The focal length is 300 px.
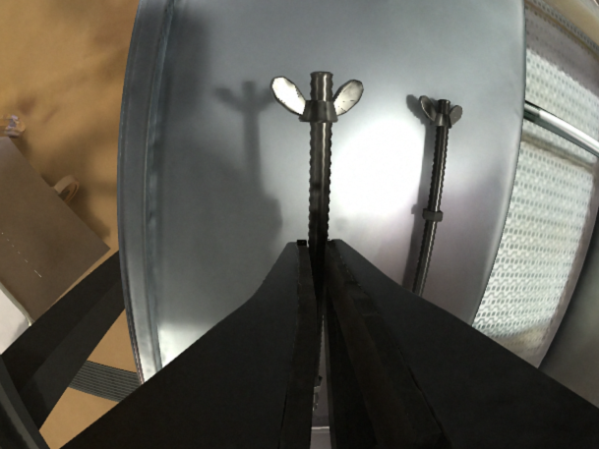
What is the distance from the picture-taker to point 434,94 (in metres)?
0.109

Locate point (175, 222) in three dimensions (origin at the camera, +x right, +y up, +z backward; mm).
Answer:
(-49, 1, -114)

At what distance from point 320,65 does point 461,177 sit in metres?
0.076

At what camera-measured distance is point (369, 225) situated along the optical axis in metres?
0.121

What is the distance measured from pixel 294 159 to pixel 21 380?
30.7 cm

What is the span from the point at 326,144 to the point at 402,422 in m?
0.059

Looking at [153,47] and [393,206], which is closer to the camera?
[153,47]

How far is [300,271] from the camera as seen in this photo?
0.060 m

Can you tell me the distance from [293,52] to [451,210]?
93 mm

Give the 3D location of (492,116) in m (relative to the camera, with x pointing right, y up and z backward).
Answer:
(0.088, 0.049, -0.113)

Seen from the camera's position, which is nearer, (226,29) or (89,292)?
(226,29)

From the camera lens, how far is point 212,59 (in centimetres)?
9.9

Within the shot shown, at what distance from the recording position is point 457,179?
12.0 centimetres

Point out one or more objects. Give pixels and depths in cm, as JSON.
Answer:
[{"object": "dark threaded rod", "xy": [425, 259], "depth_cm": 11.9}]

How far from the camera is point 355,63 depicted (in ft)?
0.340

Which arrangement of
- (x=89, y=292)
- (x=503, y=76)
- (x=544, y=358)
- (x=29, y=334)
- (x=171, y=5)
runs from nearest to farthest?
(x=171, y=5)
(x=503, y=76)
(x=29, y=334)
(x=89, y=292)
(x=544, y=358)

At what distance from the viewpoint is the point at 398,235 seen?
124mm

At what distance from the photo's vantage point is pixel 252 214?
0.380 feet
